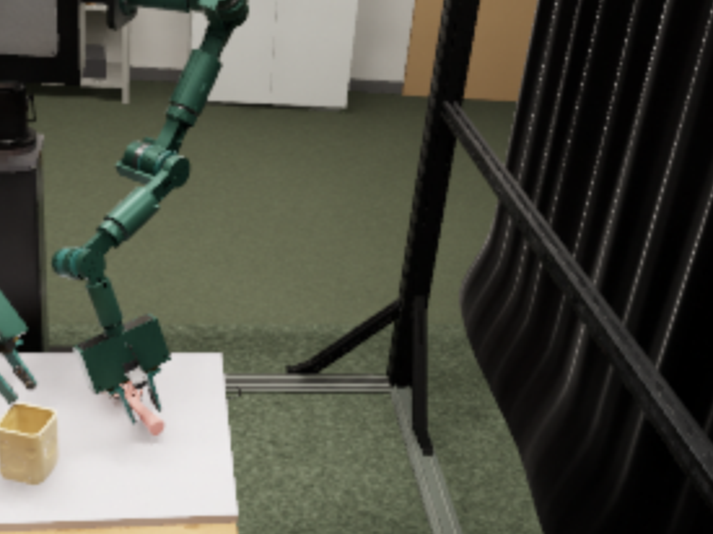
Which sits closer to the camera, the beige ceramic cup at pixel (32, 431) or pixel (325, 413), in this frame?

beige ceramic cup at pixel (32, 431)

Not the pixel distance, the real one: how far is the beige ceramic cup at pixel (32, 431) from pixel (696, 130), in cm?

147

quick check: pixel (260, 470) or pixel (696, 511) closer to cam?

pixel (696, 511)

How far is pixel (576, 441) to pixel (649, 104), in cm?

91

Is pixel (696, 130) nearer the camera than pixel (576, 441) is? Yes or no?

Yes.

